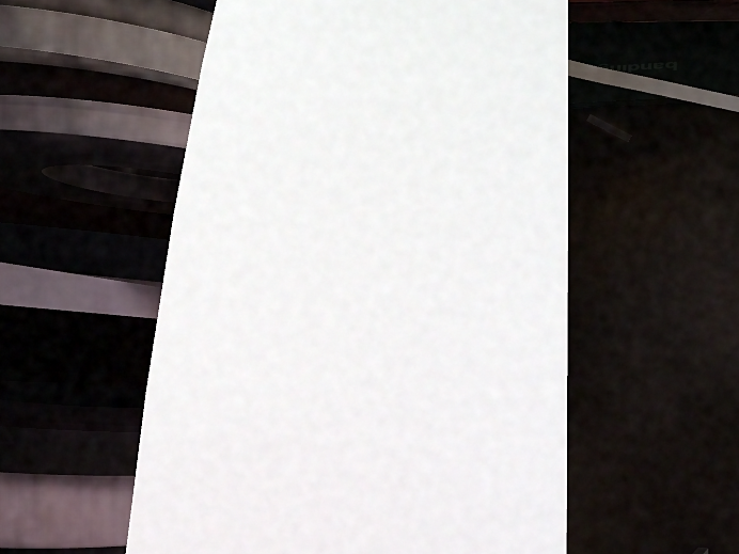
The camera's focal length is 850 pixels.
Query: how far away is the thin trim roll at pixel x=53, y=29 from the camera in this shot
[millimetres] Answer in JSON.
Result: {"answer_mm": 477}
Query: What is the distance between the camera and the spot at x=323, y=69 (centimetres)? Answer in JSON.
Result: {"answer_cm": 6.5}
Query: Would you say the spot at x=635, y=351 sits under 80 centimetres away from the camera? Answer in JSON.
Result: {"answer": false}
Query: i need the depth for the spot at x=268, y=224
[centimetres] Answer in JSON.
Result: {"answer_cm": 6.1}
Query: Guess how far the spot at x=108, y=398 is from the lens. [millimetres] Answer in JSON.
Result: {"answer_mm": 729}
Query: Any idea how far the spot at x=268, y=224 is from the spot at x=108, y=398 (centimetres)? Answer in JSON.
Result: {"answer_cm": 71.1}
